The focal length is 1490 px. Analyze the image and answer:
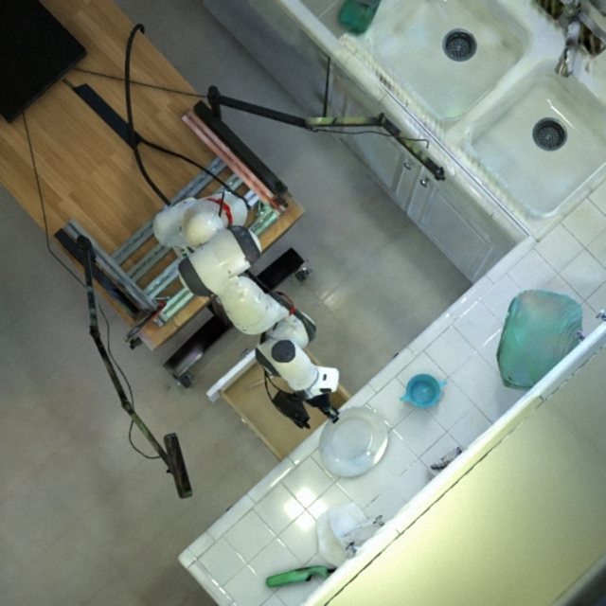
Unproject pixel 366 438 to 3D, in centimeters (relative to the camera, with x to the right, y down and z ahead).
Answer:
(18.2, 38.6, 424.2)

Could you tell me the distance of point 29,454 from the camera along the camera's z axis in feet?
17.015

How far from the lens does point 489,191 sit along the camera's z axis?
14.462 feet

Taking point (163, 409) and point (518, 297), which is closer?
point (518, 297)

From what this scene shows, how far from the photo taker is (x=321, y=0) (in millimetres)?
4512

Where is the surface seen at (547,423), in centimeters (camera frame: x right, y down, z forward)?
(47.5, 23.5, 290.0)

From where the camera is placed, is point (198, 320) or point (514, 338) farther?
point (198, 320)

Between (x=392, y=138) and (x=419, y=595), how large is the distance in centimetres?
213.2

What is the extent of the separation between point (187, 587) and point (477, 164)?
1.794m

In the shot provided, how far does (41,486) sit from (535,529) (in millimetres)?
2678

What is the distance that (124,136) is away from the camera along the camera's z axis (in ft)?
14.651

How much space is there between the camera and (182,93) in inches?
176.72

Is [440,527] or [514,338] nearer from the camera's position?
[440,527]

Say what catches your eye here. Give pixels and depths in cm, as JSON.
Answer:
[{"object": "light blue cup", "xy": [426, 385], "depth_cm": 429.5}, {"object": "white plate", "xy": [364, 431], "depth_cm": 423.2}, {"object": "green rounded block", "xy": [355, 19], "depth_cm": 445.7}]

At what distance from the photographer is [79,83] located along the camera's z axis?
4495 millimetres

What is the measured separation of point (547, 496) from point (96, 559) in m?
2.590

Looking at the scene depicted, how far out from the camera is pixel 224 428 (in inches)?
205.00

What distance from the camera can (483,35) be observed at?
15.425 ft
